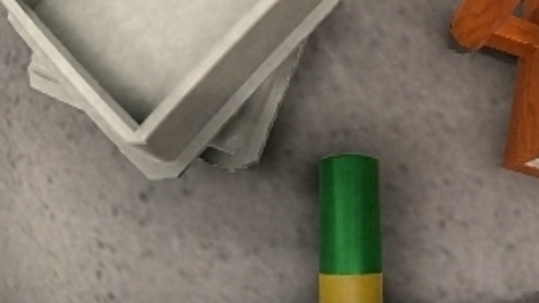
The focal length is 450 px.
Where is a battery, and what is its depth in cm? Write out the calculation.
Location: (343, 216)
Opposite edges: (319, 241), (381, 241)
Size in pixels = 381 - 319 = 62 px
Real size ≈ 1.6 cm
Depth = focal length · real size / size in pixels = 450 · 1.6 / 62 = 11.6 cm
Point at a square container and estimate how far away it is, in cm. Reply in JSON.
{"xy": [113, 0], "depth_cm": 11.4}
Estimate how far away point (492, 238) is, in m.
0.124
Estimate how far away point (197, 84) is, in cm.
8.3
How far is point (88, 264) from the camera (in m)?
0.121
